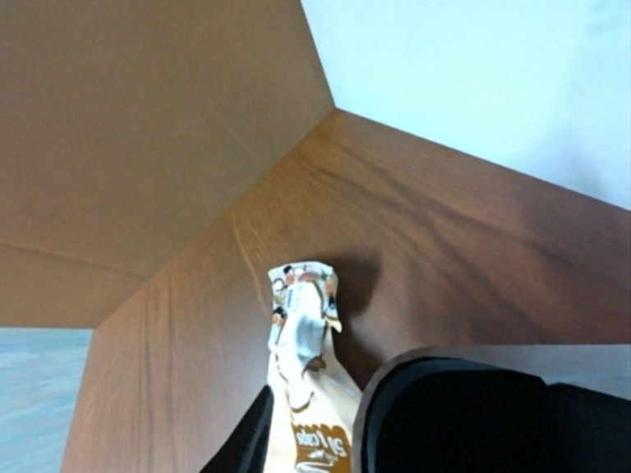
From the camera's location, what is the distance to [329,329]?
207 mm

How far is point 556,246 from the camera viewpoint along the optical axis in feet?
0.570

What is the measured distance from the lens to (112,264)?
1.286ft

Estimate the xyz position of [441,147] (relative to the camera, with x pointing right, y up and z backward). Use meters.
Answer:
(0.184, 0.130, -0.272)

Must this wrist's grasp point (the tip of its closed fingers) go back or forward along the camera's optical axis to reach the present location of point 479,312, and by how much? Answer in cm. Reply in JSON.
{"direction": "forward", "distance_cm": 8.3}

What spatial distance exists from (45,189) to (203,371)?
0.359m

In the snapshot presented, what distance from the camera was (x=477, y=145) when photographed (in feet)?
0.764

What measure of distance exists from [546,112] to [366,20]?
8.93 inches

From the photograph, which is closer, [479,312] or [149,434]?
[479,312]

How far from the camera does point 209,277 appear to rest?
1.201 feet

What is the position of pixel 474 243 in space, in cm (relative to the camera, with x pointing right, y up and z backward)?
(17.3, -0.8, -20.3)

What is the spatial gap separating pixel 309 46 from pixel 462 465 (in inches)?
19.29

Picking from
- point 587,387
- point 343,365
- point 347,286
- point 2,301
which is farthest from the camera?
point 2,301

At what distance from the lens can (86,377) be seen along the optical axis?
393 mm

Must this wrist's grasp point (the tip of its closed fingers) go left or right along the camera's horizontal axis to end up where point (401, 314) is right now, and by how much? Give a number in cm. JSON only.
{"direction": "right", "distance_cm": 7.4}

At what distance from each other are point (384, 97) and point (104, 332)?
0.768 meters

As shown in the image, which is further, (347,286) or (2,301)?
(2,301)

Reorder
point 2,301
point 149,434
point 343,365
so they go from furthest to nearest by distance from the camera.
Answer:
1. point 2,301
2. point 149,434
3. point 343,365

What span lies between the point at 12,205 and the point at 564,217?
27.05 inches

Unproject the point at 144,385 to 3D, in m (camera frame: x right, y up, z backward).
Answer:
(-0.289, -0.252, -0.315)

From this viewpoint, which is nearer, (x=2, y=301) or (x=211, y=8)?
(x=211, y=8)

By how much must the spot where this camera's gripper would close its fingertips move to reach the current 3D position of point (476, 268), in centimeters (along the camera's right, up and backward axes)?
(14.7, 4.6, -9.8)

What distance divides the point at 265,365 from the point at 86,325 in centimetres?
52.4

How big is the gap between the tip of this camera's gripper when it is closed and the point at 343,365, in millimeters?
128

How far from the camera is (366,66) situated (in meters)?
0.287

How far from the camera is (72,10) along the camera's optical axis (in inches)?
8.19

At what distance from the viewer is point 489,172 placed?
0.748 feet
